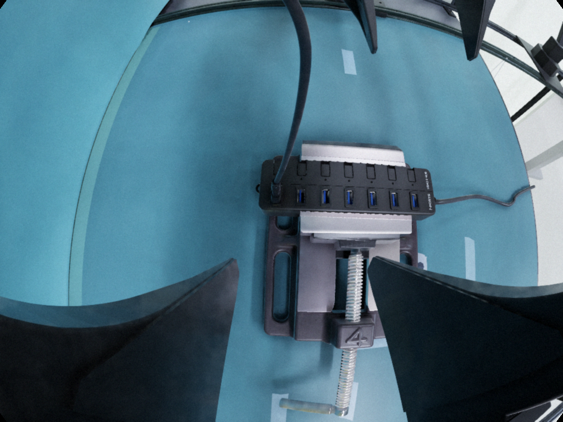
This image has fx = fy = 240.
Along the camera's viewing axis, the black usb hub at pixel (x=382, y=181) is 19.9 cm out.
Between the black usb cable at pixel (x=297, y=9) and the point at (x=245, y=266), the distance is 23.1 cm.
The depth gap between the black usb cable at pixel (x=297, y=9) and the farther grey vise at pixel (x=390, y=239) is 14.7 cm.
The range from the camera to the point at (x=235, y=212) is 25.8 cm.
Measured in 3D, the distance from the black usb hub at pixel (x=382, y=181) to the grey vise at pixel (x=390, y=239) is 5.3 cm.
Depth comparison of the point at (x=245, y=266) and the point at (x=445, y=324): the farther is the point at (x=245, y=266).
